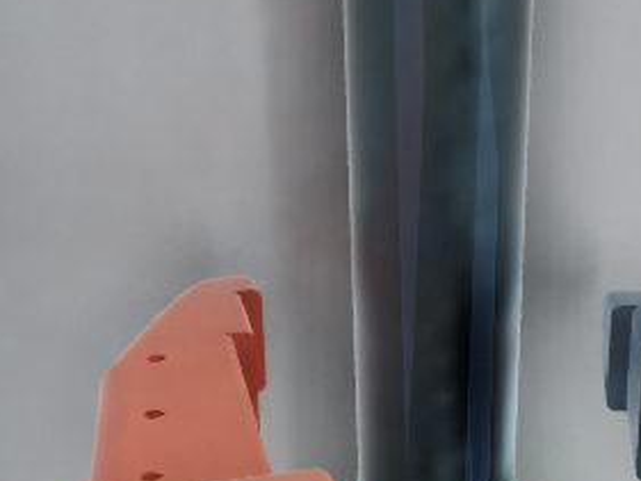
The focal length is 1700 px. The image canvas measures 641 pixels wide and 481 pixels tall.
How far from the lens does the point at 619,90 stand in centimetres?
16.2

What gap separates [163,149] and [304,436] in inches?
1.64

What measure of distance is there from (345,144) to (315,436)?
4.1cm

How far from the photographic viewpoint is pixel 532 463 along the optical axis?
195mm

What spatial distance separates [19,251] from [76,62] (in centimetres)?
2.5

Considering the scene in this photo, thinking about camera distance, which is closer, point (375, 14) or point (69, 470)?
point (375, 14)

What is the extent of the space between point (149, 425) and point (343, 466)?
0.062 m

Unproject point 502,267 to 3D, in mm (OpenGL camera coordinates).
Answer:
(17, -3, -159)

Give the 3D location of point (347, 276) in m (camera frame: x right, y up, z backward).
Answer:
(0.003, -0.004, -0.179)

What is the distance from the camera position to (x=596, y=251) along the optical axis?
0.572ft

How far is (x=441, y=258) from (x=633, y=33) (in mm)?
28

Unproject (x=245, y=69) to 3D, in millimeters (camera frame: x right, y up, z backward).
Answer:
(-7, 16, -164)

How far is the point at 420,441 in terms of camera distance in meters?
0.170

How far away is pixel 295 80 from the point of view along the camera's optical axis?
164 mm

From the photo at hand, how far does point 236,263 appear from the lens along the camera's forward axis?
0.179 m

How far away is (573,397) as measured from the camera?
188mm

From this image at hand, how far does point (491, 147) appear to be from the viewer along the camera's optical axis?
14.9 cm

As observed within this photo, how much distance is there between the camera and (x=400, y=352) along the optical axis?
0.163m

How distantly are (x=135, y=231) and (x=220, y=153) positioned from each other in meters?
0.014
